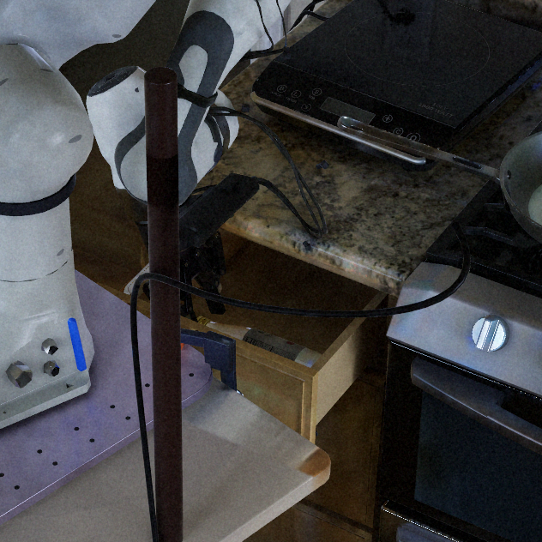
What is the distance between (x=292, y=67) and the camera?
7.919 feet

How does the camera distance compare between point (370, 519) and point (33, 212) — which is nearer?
point (33, 212)

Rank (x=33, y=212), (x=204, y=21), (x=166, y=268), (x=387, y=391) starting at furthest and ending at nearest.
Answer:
(x=387, y=391) > (x=204, y=21) > (x=33, y=212) > (x=166, y=268)

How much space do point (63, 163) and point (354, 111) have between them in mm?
757

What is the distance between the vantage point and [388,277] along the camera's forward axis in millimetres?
2162

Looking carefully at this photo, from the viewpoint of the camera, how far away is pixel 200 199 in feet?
7.08

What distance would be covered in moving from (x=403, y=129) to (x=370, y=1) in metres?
0.33

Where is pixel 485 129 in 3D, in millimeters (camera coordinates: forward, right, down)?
(2416, 294, -193)

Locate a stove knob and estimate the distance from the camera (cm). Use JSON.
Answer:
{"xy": [493, 331], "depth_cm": 205.5}

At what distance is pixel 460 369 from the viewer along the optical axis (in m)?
2.12

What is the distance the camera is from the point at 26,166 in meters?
1.65

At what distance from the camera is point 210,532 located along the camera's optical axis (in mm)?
1765

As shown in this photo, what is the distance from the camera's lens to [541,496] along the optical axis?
7.068ft

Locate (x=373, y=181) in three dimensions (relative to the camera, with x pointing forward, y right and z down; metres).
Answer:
(2.312, 0.134, -0.118)

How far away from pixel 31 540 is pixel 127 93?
58.6 centimetres

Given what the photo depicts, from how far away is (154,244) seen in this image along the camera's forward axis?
1516mm

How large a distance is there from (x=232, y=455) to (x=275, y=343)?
1.256 feet

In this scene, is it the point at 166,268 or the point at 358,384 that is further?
the point at 358,384
